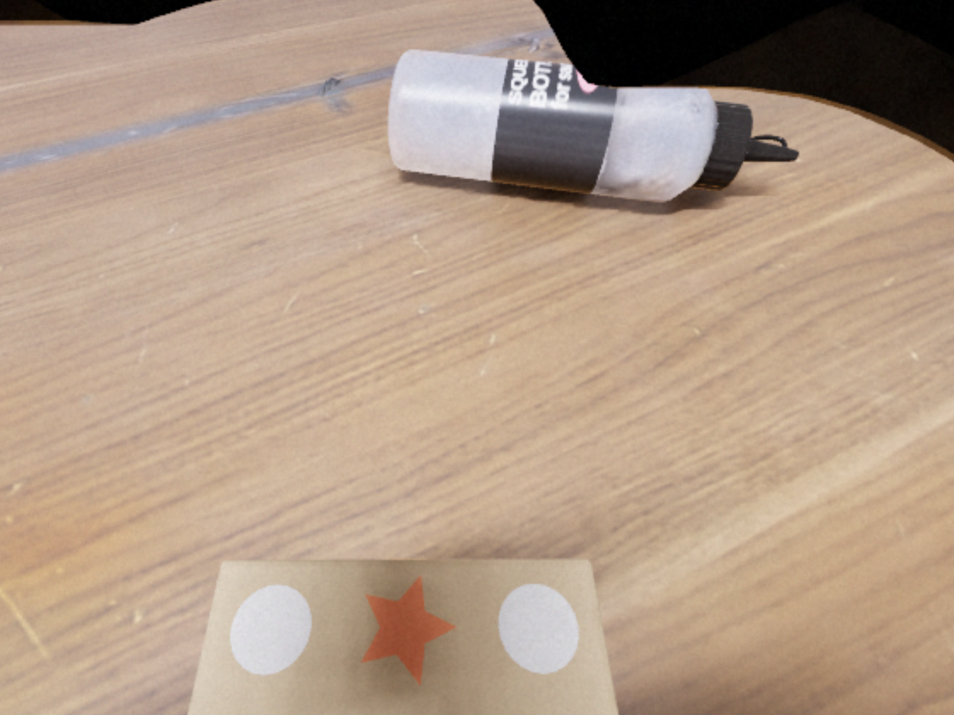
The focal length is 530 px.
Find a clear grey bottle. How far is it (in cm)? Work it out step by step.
Position in the image: (505, 109)
Edges: (388, 105), (711, 145)
Size in the image = sqrt((711 - 388)^2 + (145 - 105)^2) = 325 px
Real size ≈ 15.8 cm
Depth = focal length * real size / size in the image = 530 * 15.8 / 325 = 25.8 cm
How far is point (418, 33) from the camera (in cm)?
42.5
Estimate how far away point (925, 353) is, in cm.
23.6
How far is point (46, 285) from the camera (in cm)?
26.0
